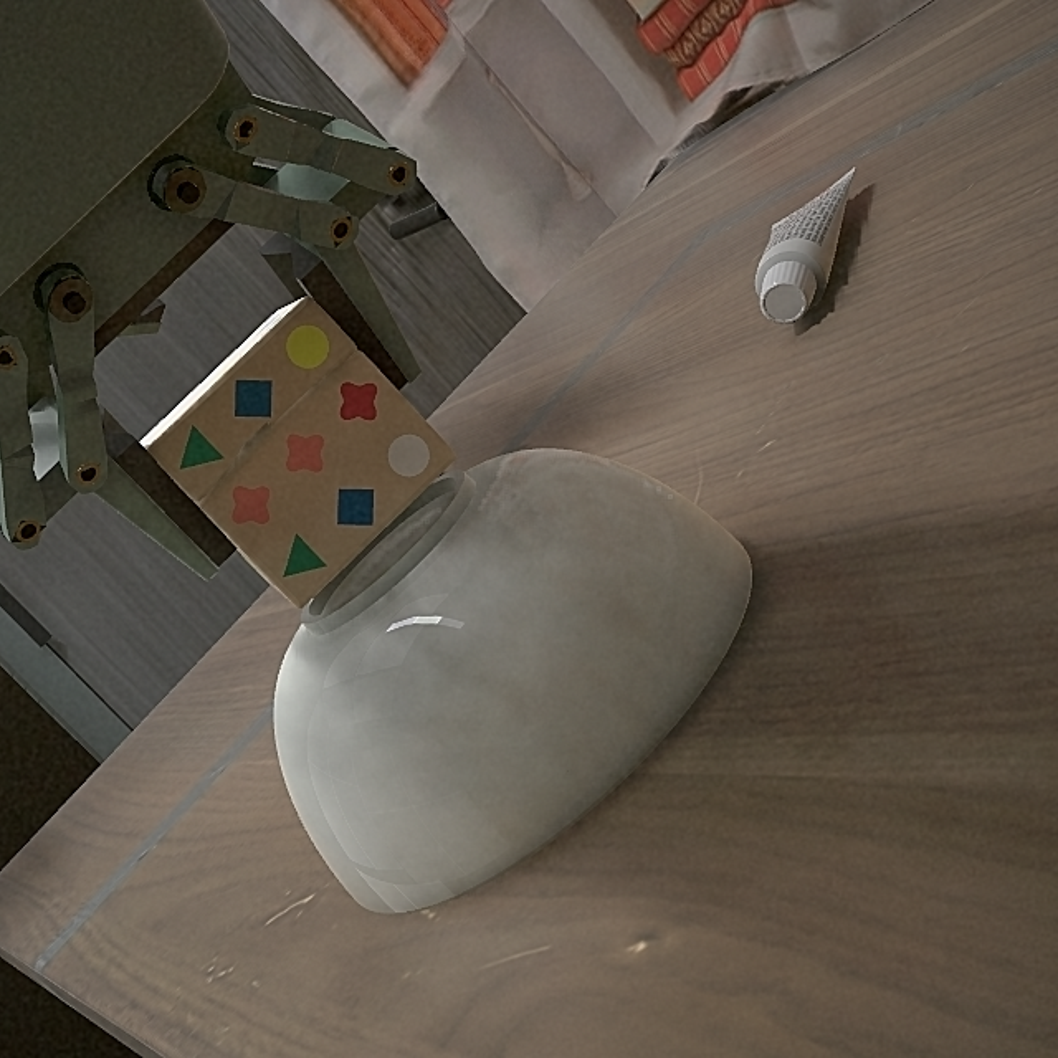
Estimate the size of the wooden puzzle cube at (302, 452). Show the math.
Actual span ≈ 5.8 cm
Edges: (219, 366), (379, 533)
Span in pixels = sqrt((379 - 219)^2 + (533 - 366)^2) = 231 px
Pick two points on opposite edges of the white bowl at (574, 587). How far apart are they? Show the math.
Actual span ≈ 12.8 cm
Edges: (312, 840), (674, 489)
Span in pixels = sqrt((674 - 312)^2 + (840 - 489)^2) = 504 px
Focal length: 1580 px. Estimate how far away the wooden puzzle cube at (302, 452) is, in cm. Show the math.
Depth = focal length * actual span / span in pixels = 1580 * 5.8 / 231 = 39.7 cm
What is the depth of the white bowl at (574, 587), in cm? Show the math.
Depth = focal length * actual span / span in pixels = 1580 * 12.8 / 504 = 40.1 cm
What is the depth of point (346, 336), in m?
0.393
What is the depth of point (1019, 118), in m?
0.538
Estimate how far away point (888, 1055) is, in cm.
22.7
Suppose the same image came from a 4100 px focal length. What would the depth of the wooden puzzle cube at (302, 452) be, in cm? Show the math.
Depth = focal length * actual span / span in pixels = 4100 * 5.8 / 231 = 102.9 cm
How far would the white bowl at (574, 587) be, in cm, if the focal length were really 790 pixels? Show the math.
Depth = focal length * actual span / span in pixels = 790 * 12.8 / 504 = 20.1 cm
